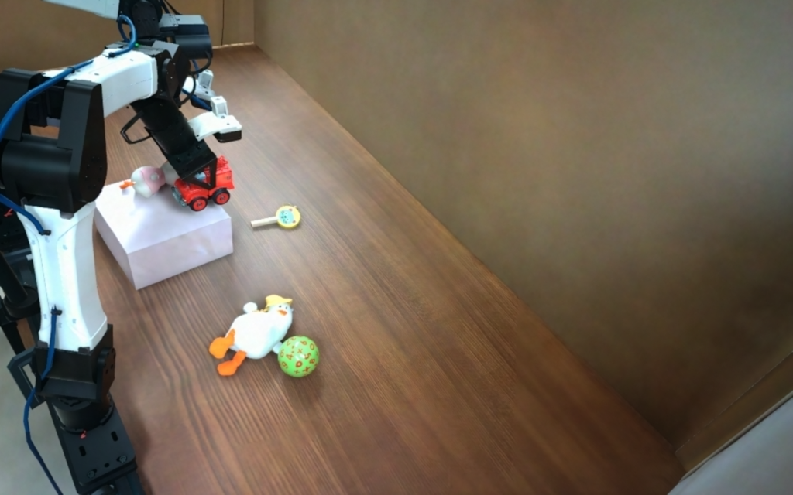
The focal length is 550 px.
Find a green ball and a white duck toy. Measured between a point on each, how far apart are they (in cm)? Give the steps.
Green ball: pixel (303, 359), depth ≈ 87.5 cm
White duck toy: pixel (255, 340), depth ≈ 88.4 cm
Difference in the image plane ≈ 8.3 cm
Depth difference = 88.4 - 87.5 = 0.9 cm
Distance = √(difference in the image plane² + depth difference²) = √(8.3² + 0.9²) = 8.3 cm
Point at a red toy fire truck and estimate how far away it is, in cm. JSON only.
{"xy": [223, 180], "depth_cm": 98.4}
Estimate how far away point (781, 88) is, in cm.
64.7
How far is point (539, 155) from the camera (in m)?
0.97
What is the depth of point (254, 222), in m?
1.14
